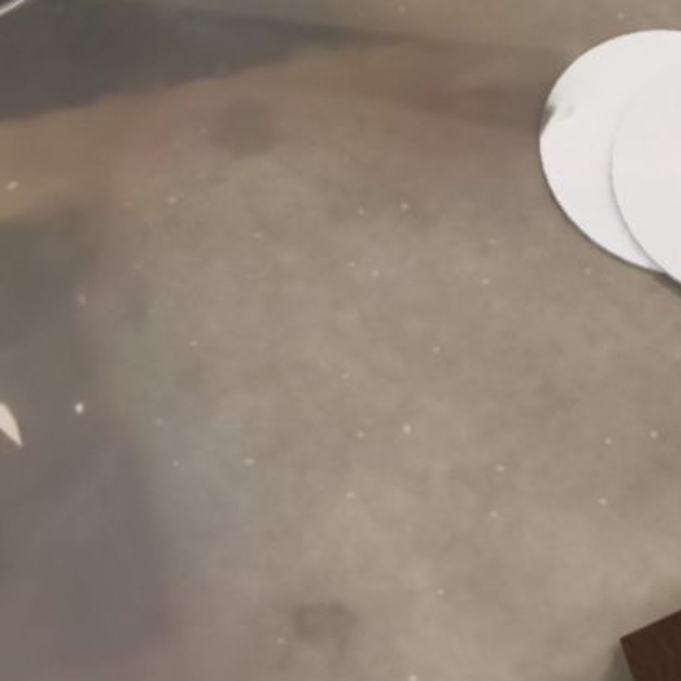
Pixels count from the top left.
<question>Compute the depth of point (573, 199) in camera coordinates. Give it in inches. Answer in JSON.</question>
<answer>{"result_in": 34.9}</answer>
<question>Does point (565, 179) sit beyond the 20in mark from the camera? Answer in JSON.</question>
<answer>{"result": true}</answer>
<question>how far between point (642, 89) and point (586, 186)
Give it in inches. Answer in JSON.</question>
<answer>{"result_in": 3.7}</answer>
